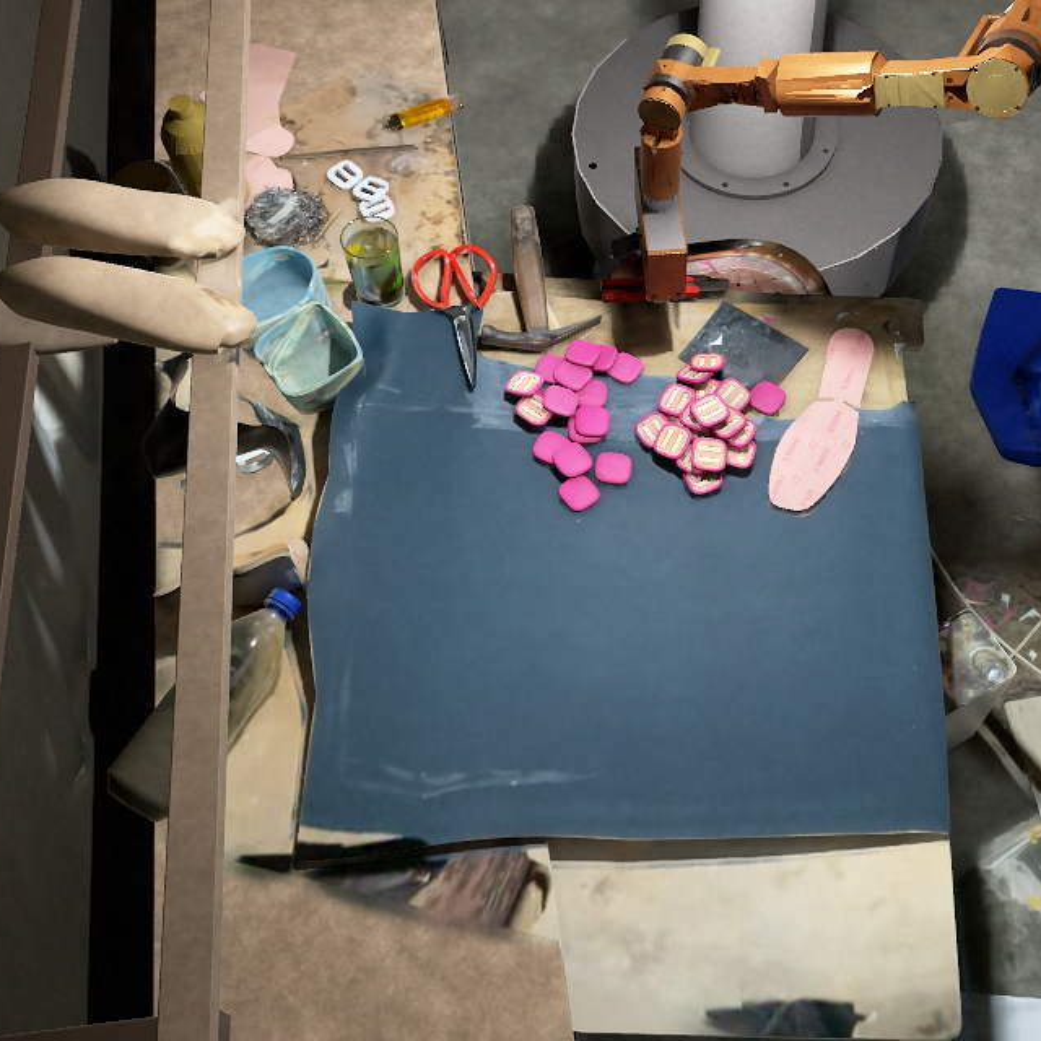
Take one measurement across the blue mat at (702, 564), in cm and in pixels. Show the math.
Real size ≈ 67.1 cm
Endpoints: (307, 582), (930, 555)
Size in pixels = √((930 - 307)² + (582 - 555)²) = 624 px
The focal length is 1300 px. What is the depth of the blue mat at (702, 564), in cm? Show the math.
Distance = focal length · real size / size in pixels = 1300 · 67.1 / 624 = 139.8 cm
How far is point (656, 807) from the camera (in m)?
1.29
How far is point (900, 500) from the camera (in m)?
1.47
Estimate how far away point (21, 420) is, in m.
1.19
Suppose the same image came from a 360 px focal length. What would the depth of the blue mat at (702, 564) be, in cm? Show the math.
Distance = focal length · real size / size in pixels = 360 · 67.1 / 624 = 38.7 cm
